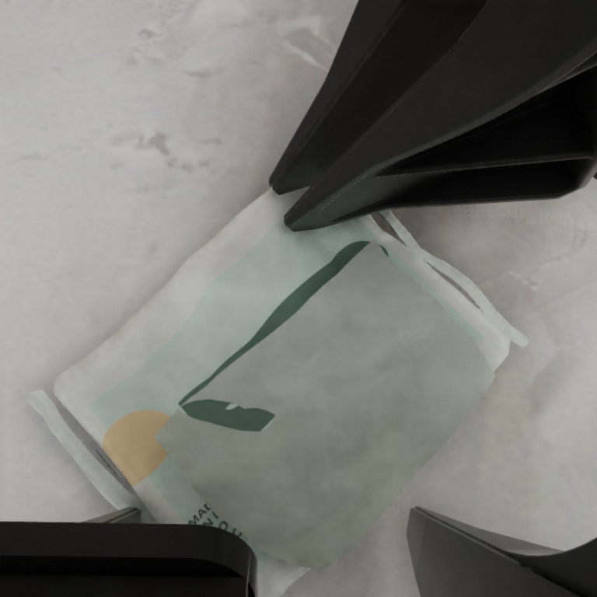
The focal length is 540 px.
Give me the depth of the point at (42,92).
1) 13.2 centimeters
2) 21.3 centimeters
2)
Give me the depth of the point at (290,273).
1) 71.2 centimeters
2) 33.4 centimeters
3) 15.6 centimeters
3)
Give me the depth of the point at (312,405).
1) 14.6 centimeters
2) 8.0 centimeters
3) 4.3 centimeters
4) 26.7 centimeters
1)
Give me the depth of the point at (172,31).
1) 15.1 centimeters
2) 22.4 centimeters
2)
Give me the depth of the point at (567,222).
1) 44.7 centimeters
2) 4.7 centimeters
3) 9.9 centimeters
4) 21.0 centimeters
4)
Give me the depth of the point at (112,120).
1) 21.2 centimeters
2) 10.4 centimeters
1)
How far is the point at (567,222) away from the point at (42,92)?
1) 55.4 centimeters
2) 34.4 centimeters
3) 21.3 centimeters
3)
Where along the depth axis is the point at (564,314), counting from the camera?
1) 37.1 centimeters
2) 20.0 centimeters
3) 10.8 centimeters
2)
